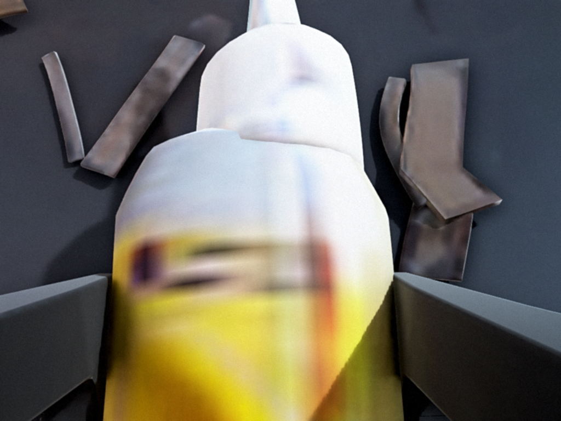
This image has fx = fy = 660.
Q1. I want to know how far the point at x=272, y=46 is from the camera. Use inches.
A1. 3.5 in.

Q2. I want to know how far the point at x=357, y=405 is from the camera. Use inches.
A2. 2.6 in.

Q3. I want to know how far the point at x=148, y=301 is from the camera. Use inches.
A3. 2.8 in.

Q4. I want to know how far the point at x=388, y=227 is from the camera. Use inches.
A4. 3.2 in.

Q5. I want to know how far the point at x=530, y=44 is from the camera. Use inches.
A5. 5.3 in.

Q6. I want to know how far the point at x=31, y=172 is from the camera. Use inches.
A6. 4.7 in.

